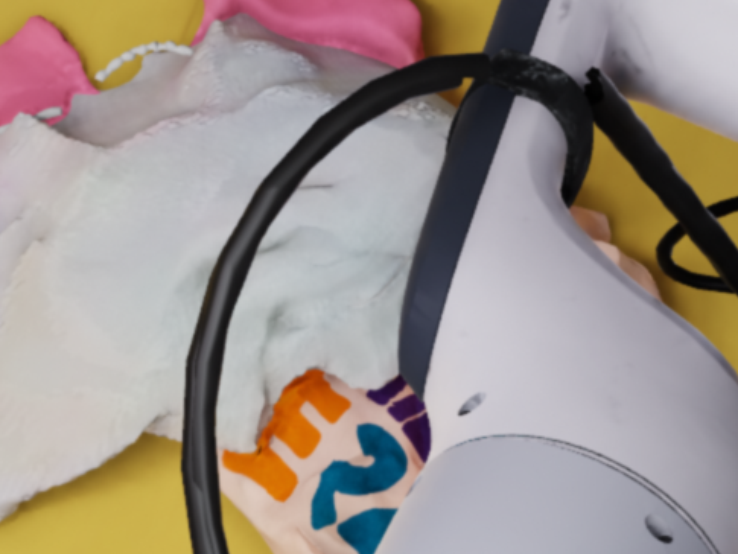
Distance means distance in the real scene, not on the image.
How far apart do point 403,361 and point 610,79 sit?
0.159 metres

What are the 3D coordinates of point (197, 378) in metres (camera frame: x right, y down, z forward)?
(-0.054, 0.032, 1.539)

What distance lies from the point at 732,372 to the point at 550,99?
0.129 meters

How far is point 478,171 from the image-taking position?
5.132 ft

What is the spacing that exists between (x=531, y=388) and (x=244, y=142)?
650 millimetres

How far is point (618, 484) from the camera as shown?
57.33 inches

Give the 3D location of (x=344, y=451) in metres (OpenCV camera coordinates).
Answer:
(-0.011, 0.076, 2.134)

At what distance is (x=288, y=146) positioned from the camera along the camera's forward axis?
211.0 centimetres

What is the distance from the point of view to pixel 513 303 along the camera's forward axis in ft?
4.978

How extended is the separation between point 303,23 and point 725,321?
0.235 m

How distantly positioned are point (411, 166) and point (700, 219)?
46.3cm

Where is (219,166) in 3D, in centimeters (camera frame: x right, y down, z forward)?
(-6.5, -4.8, 211.7)

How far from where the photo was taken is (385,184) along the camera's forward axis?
2.085 metres

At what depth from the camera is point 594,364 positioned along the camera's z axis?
58.62 inches

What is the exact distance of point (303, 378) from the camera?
2.137m

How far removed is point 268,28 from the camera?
2229 mm

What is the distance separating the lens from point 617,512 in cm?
145.1

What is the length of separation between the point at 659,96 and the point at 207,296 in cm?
20.4
